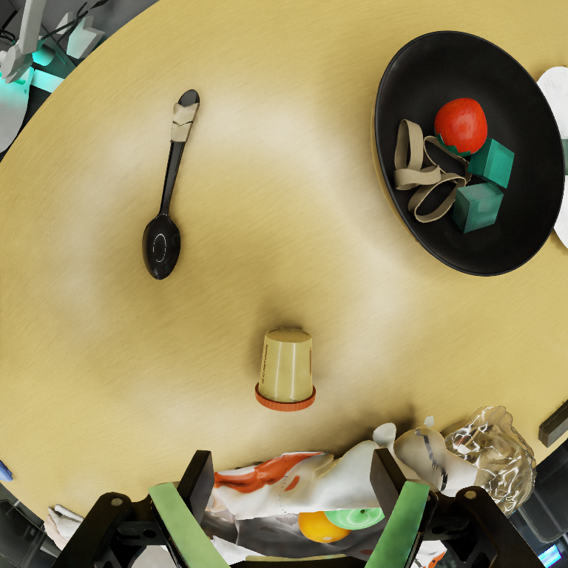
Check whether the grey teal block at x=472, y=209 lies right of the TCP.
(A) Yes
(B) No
(A)
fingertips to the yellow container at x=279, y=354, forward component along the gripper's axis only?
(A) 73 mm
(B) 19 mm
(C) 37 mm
(A)
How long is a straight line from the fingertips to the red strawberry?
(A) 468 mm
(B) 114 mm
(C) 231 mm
(C)
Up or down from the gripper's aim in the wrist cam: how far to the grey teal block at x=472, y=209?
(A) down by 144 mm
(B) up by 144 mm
(B)
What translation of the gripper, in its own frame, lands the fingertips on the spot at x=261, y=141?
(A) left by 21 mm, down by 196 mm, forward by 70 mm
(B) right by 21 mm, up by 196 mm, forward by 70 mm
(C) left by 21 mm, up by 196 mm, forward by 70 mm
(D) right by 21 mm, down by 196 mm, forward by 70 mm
(C)
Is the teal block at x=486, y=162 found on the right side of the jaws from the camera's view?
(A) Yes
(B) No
(A)
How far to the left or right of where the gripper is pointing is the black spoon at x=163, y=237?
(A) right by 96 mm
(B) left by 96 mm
(B)
